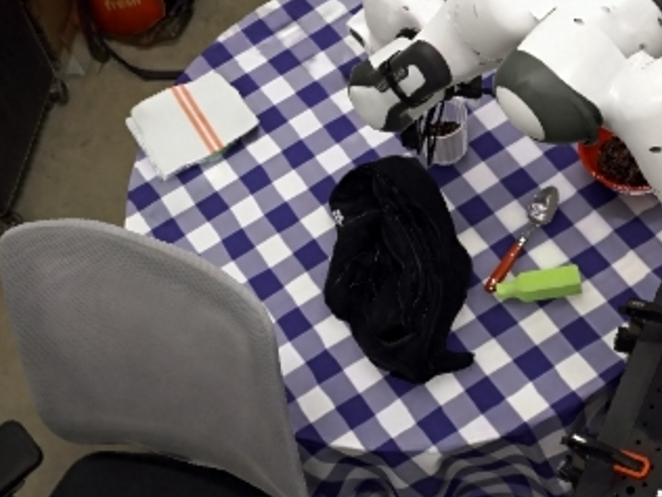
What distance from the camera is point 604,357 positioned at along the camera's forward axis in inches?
87.76

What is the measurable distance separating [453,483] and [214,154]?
0.643 m

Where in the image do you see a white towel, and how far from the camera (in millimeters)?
(183, 112), 2544 millimeters

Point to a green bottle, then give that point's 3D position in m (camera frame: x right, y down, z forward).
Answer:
(558, 288), at (0.322, 0.056, 2.266)

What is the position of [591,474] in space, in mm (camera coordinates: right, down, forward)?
(322, 280, 1993)

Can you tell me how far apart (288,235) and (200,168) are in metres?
0.205

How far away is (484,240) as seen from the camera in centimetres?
236.0

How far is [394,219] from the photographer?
89.19 inches

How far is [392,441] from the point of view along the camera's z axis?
221.4 centimetres

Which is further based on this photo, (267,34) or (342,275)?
(267,34)

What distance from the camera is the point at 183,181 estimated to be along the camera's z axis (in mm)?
2511

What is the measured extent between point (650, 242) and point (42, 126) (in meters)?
1.716

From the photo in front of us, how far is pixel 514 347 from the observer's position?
2.260 meters

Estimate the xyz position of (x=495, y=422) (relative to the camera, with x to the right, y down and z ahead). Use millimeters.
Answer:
(226, 239, 2203)

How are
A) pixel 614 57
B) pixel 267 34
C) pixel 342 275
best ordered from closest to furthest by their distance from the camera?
pixel 614 57 < pixel 342 275 < pixel 267 34

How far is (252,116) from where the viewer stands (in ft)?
8.251

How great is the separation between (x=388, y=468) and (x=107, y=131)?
1.535 meters

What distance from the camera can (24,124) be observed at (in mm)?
3420

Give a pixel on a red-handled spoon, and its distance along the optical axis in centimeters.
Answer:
[545, 202], 236.5 centimeters
